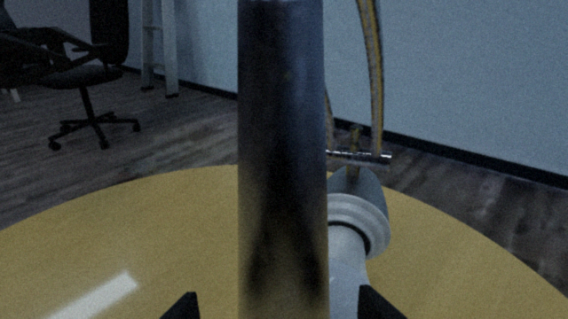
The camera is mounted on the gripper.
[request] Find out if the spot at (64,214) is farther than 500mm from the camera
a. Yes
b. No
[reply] b.
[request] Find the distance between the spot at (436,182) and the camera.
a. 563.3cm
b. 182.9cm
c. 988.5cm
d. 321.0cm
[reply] b.
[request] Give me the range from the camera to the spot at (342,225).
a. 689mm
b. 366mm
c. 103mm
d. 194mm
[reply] d.
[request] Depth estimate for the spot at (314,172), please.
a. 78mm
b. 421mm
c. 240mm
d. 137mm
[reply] a.
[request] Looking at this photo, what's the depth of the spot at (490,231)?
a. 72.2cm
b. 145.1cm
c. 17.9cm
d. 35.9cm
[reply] b.
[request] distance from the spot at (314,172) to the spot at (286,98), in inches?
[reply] 0.8in
